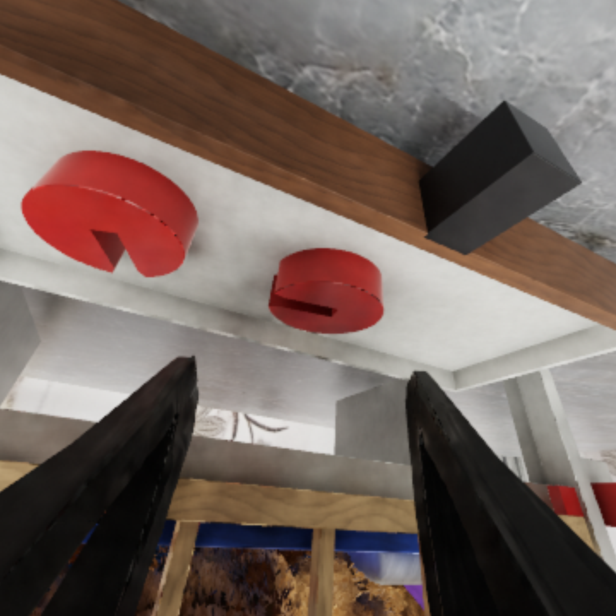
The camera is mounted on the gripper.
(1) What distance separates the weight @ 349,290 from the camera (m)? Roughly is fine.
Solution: It's 0.11 m away.
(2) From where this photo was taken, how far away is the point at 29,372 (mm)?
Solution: About 404 mm.
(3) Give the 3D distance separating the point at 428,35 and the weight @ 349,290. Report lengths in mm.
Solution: Looks like 78 mm.
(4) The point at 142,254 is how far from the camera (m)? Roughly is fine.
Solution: Its depth is about 0.11 m.
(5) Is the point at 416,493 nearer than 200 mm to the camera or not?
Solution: yes
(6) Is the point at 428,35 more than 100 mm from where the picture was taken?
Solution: no
